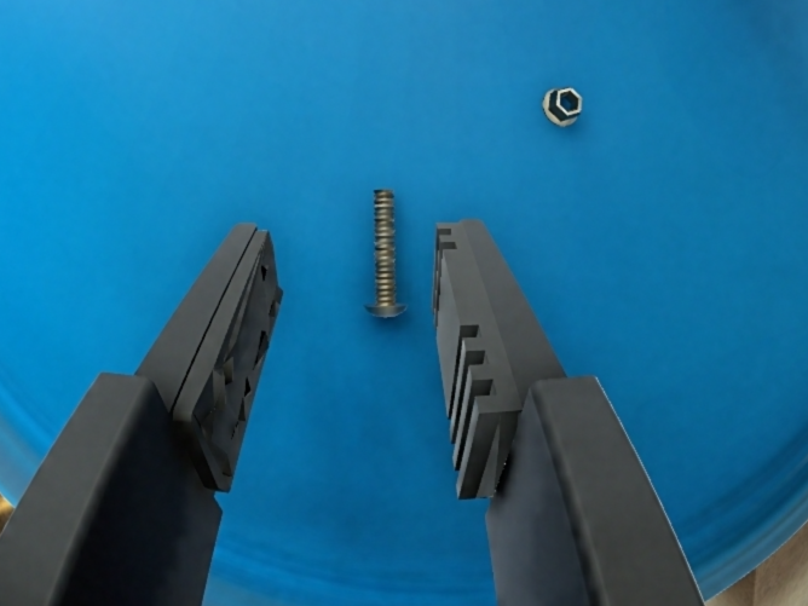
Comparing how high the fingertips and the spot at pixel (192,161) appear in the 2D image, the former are lower.
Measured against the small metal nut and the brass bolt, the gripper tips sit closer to the brass bolt.
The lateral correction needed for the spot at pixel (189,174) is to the left.
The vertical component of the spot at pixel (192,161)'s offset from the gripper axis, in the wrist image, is 0.5 centimetres up.
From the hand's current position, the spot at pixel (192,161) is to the left.
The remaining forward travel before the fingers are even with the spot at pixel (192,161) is 4.0 centimetres.
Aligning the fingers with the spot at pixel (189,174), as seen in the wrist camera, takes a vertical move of 0.2 centimetres up.
